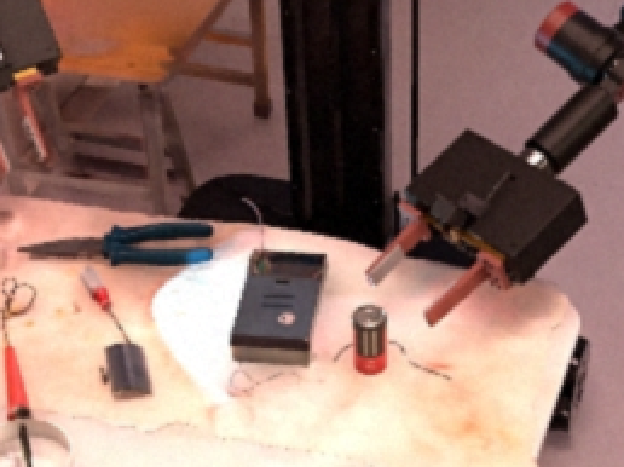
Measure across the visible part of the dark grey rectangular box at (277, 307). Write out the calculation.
Real size ≈ 7.8 cm
Edges: (239, 299), (319, 316)
Apparent size = √((319 − 239)² + (316 − 299)²) = 82 px
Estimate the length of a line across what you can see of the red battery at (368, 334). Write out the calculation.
Real size ≈ 6.4 cm
Edges: (368, 305), (368, 374)
Apparent size = 374 − 305 = 69 px
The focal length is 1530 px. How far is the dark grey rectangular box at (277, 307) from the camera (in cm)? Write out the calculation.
Depth = focal length × real size ÷ apparent size = 1530 × 7.8 ÷ 82 = 145.5 cm
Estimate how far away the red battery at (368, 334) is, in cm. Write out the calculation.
Depth = focal length × real size ÷ apparent size = 1530 × 6.4 ÷ 69 = 141.9 cm
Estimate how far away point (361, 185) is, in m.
2.179
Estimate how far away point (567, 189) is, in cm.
135.1
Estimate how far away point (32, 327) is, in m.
1.477
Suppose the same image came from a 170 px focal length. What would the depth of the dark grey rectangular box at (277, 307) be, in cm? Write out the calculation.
Depth = focal length × real size ÷ apparent size = 170 × 7.8 ÷ 82 = 16.2 cm
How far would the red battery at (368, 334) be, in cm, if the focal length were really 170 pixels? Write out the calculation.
Depth = focal length × real size ÷ apparent size = 170 × 6.4 ÷ 69 = 15.8 cm
